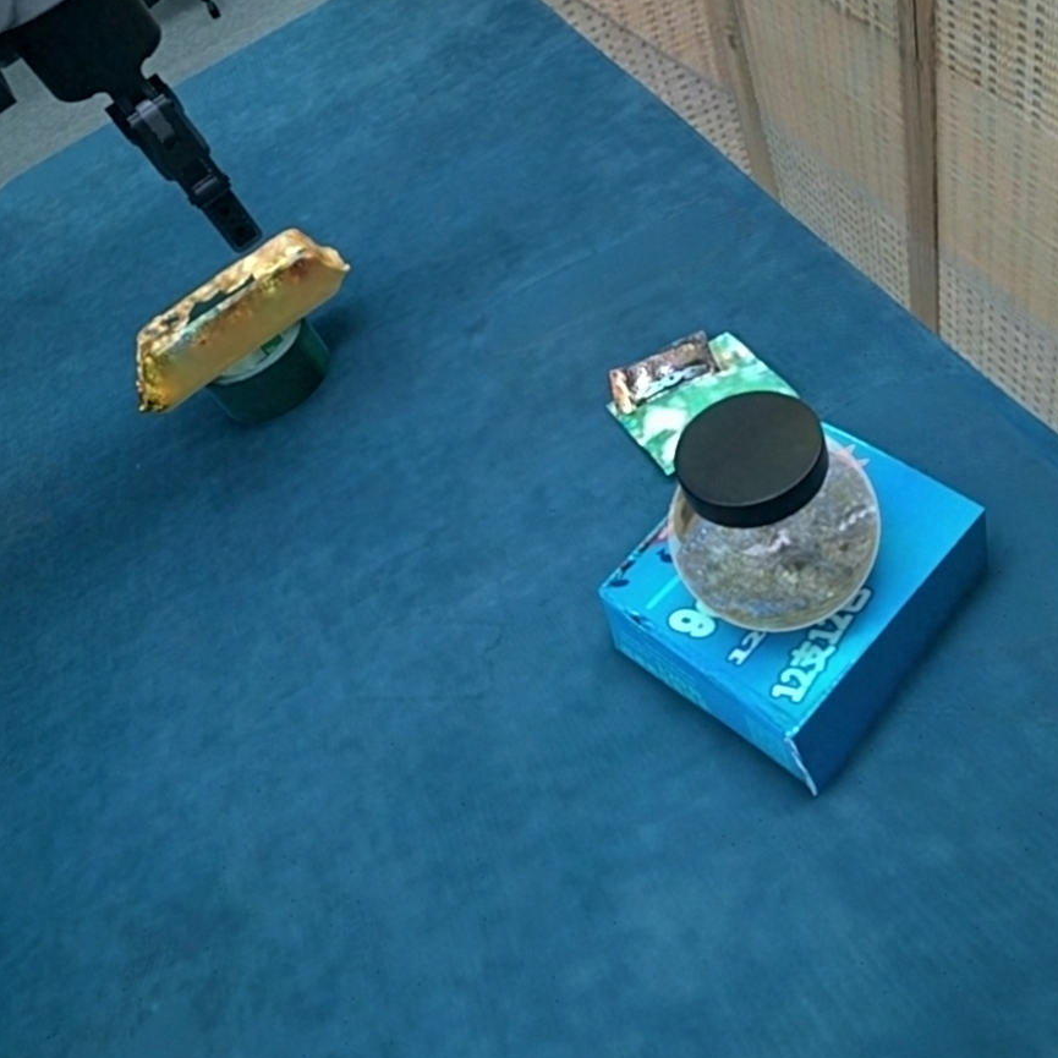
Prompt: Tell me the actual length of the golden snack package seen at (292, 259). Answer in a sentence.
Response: The estimated length of the golden snack package seen at (292, 259) is 181 millimeters.

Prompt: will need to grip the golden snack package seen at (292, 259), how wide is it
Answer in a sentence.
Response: The physical width of the golden snack package seen at (292, 259) comes out to 62 millimeters.

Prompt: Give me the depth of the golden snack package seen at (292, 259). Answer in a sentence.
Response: The golden snack package seen at (292, 259) lies at roughly 781 millimeters from the camera.

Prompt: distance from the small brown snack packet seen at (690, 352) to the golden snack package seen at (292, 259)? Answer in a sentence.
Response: Going straight from the small brown snack packet seen at (690, 352) to the golden snack package seen at (292, 259) covers 323 millimeters.

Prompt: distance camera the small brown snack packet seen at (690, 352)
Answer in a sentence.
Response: Measured from the camera, the small brown snack packet seen at (690, 352) is 696 millimeters away.

